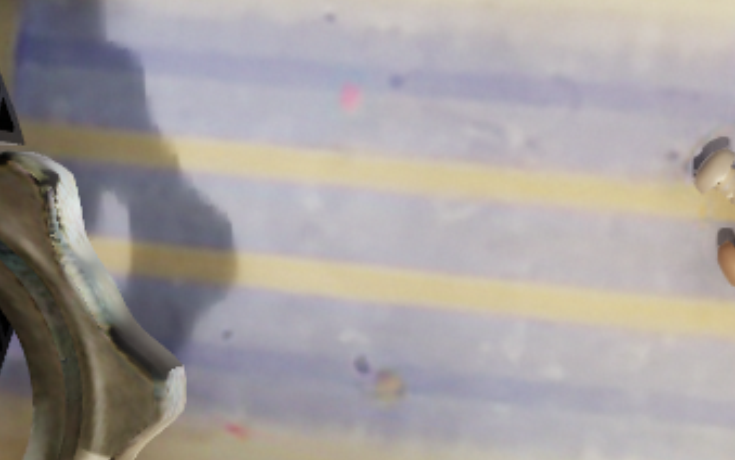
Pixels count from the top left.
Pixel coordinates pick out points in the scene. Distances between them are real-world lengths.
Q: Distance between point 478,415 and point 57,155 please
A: roughly 8.4 cm
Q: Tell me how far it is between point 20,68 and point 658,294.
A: roughly 11.3 cm
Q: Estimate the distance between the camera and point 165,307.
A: roughly 22.1 cm
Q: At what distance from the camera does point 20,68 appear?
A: roughly 22.6 cm
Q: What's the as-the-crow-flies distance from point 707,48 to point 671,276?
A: roughly 3.7 cm
